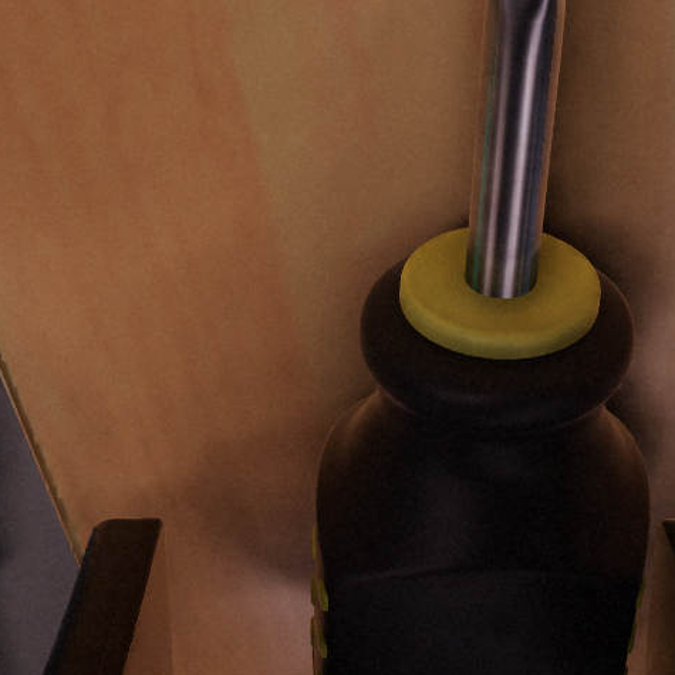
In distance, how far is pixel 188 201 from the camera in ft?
0.495

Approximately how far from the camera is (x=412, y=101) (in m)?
0.144

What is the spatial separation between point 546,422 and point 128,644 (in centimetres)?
4.1

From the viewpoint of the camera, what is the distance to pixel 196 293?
0.516ft

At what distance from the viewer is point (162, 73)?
14.3cm

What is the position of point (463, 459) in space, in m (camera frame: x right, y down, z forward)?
(0.011, 0.011, 0.136)

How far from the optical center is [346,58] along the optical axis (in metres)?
0.141

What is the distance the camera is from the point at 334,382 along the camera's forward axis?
0.538 ft

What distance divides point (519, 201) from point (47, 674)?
0.056 meters

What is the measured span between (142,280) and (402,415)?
3.3cm

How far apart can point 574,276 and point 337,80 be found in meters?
0.028

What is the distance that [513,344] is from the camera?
0.427 ft

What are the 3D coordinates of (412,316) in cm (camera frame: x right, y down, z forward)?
(0.6, -0.2, 13.4)

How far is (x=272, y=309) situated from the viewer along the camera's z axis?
0.158 m

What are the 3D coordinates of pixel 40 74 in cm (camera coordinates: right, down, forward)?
(-2.7, -2.3, 14.3)

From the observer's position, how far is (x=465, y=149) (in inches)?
5.78
